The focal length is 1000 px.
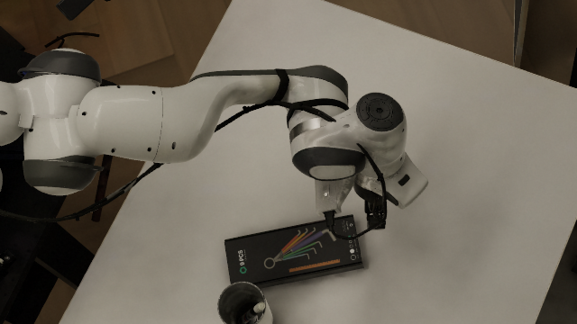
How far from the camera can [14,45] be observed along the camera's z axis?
2920 millimetres

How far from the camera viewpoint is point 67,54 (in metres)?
1.464

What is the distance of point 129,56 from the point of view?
287.9cm

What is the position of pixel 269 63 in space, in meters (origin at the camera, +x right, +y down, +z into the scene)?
(-0.039, -0.198, 2.002)

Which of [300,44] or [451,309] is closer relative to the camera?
[451,309]

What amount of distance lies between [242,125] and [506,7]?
1.136 m

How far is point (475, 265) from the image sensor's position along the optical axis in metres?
1.803

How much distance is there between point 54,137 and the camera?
143.8 centimetres

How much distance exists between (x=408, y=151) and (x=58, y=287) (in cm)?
119.4

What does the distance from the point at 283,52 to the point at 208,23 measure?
3.025ft

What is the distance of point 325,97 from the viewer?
4.992 ft

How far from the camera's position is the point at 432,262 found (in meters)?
1.816

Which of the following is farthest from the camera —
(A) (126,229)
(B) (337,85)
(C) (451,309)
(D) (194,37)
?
(D) (194,37)

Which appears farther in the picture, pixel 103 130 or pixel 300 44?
pixel 300 44

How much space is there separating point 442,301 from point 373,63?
0.493 metres

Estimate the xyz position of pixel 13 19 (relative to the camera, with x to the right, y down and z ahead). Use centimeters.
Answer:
(-81.8, -42.6, 297.1)

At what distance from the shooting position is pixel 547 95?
1899 millimetres

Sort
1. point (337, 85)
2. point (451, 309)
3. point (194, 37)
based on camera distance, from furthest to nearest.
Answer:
point (194, 37) → point (451, 309) → point (337, 85)

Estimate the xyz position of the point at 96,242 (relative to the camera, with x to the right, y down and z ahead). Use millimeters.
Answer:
(-520, 218, 2694)

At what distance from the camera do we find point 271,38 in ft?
6.631

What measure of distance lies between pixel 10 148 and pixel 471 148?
884 millimetres

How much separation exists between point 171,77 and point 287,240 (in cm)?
112.6

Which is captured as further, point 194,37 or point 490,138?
point 194,37
